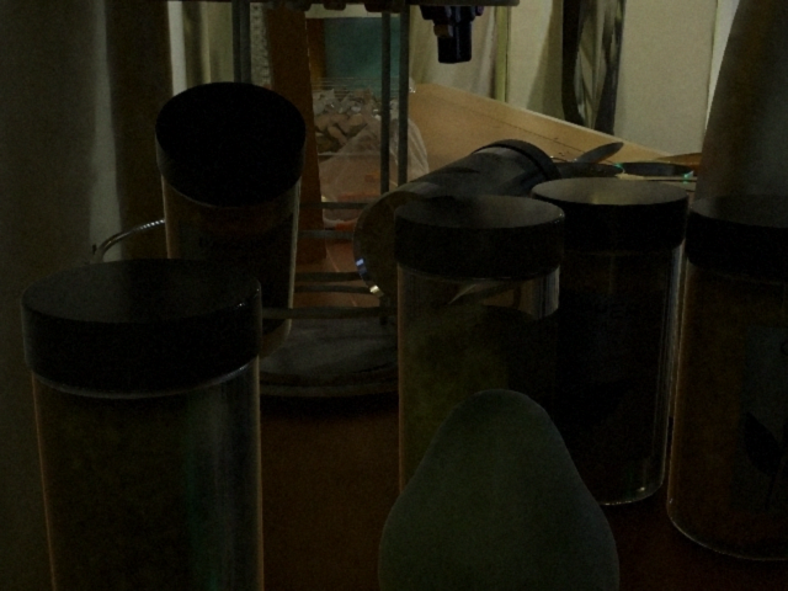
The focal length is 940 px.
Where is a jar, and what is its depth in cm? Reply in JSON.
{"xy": [191, 463], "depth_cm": 17.1}
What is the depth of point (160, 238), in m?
0.871
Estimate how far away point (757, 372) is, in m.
0.235
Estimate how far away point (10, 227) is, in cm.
22.7
